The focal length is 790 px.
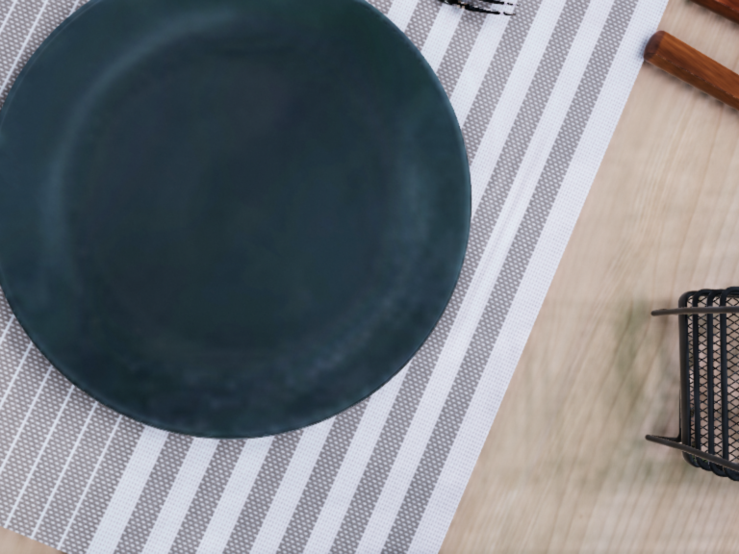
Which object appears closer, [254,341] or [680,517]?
[254,341]

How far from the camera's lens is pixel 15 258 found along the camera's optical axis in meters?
0.34

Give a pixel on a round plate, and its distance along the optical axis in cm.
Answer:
(334, 230), 36.9 cm

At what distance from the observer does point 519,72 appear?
391 millimetres

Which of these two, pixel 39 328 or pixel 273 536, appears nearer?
pixel 39 328

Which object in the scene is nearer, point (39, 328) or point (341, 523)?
point (39, 328)

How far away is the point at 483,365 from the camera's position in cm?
37.9

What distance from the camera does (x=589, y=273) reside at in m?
0.39

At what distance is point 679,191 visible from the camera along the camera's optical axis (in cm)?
39.7

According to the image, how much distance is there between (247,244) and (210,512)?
12.4cm

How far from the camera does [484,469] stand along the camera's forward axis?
37.8cm

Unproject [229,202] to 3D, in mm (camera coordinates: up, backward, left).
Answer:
(35, -366, 65)

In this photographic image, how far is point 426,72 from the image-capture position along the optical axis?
0.36 meters

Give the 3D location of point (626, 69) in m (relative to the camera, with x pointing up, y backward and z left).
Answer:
(0.104, -0.396, -0.129)

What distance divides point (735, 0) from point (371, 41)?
7.40 inches

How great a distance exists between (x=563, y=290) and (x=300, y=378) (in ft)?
0.45

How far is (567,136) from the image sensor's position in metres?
0.39

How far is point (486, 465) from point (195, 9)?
0.830 feet
